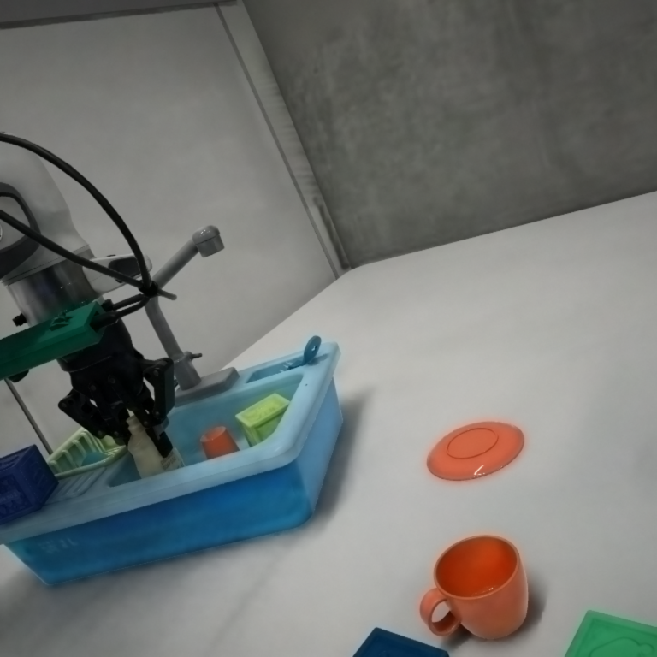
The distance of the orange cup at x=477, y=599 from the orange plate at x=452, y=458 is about 226 mm.
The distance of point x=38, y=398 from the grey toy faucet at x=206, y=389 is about 344 mm.
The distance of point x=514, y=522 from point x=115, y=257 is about 440 mm.
